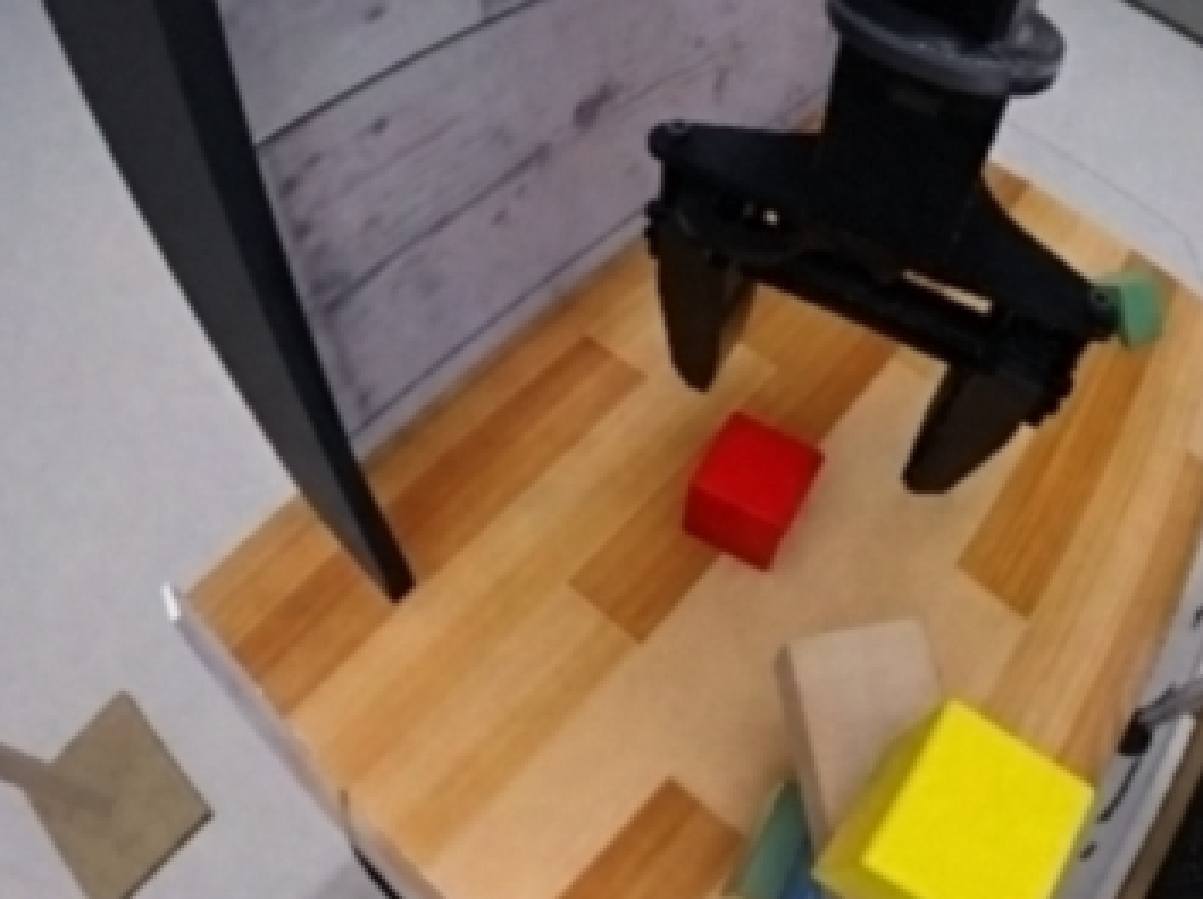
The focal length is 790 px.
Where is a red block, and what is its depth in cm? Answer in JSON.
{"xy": [768, 461], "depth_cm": 21.5}
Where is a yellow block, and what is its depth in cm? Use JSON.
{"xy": [972, 856], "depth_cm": 9.5}
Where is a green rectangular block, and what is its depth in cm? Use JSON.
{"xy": [785, 808], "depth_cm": 16.8}
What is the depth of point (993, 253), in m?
0.134
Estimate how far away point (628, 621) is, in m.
0.223
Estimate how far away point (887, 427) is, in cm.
25.6
